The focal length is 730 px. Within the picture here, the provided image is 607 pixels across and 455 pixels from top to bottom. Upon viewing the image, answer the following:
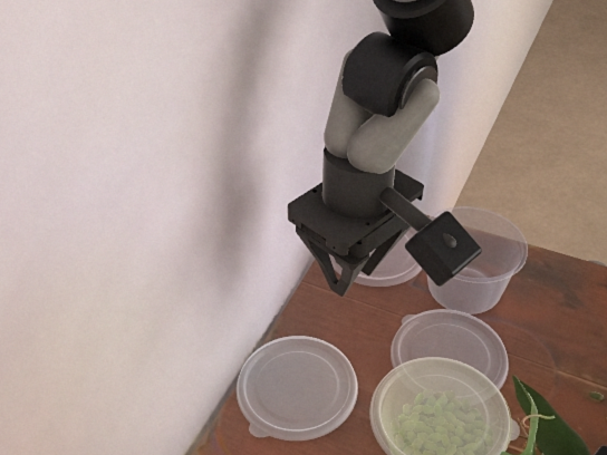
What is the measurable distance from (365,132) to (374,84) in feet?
0.120

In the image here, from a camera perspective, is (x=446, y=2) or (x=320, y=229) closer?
(x=446, y=2)

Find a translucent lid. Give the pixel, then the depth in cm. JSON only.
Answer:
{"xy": [281, 380], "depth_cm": 73.5}

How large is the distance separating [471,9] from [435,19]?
1.73 inches

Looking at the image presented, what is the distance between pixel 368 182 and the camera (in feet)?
1.795

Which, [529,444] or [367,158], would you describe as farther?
[529,444]

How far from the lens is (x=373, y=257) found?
2.121 feet

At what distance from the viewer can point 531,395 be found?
2.058ft

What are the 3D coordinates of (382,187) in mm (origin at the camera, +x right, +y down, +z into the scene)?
(61, -30, 557)

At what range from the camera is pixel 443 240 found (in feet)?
1.757

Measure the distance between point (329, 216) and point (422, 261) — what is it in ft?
0.272

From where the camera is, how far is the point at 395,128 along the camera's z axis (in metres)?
0.524

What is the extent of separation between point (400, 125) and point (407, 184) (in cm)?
9.1

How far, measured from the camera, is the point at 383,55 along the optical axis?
517mm

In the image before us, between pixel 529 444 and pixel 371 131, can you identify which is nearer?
pixel 371 131

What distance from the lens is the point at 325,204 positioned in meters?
0.584

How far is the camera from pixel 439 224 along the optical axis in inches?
21.29

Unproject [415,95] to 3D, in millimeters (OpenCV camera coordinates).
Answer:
(80, -94, 516)
